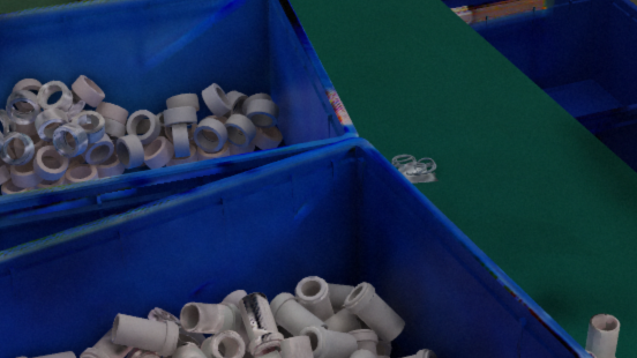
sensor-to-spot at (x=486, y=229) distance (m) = 1.30
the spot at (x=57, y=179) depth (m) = 1.34
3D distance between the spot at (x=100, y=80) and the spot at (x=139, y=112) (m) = 0.06
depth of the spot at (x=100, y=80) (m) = 1.40
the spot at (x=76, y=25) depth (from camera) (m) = 1.36
